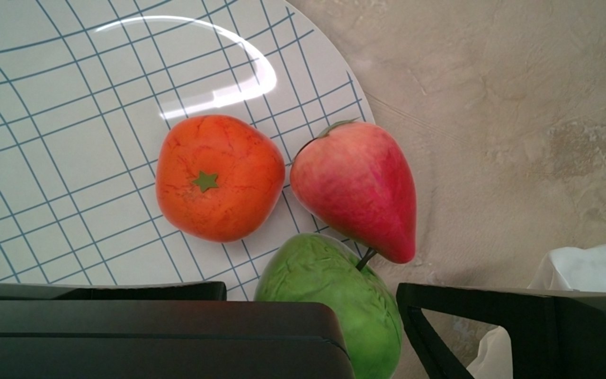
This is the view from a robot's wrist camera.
Operator: Is the distance from the camera to the red strawberry seen at (x=381, y=202) smaller than the distance from the camera to the surface at (x=188, y=115)? Write 1 for yes and 0 for no.
Robot: 1
Operator: If I drew a straight line from the orange-red round fruit seen at (x=211, y=164) to the red strawberry seen at (x=381, y=202), how long would it be? In cm, please.
Robot: 7 cm
Operator: depth check: the orange-red round fruit seen at (x=211, y=164) beyond the surface at (x=303, y=7)? Write 1 for yes and 0 for no.
Robot: 0
Operator: What's the camera's distance to the surface at (x=419, y=239)? In cm, please.
Robot: 15 cm
Operator: Where along the depth axis is the surface at (x=311, y=149), counting from the camera? In cm, please.
Robot: 8 cm
